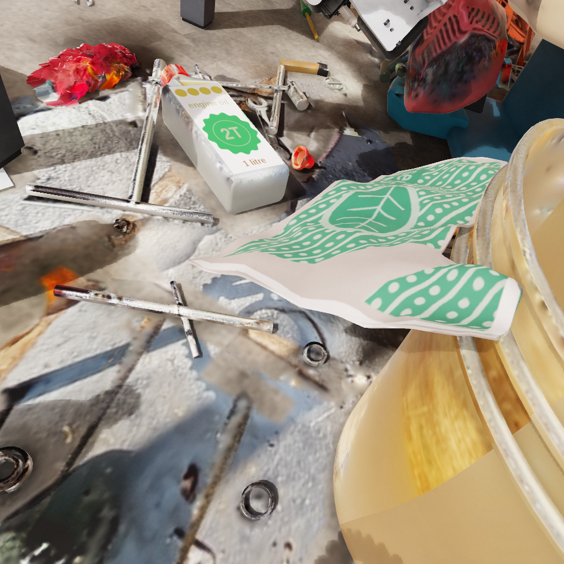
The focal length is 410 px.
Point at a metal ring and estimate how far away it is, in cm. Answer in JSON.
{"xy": [241, 500], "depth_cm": 31.1}
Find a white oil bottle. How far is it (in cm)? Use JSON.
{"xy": [187, 114], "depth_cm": 48.2}
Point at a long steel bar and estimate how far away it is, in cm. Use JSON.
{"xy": [71, 294], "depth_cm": 36.3}
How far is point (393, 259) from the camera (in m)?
0.156
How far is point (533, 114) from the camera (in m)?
0.743
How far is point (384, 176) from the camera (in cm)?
27.9
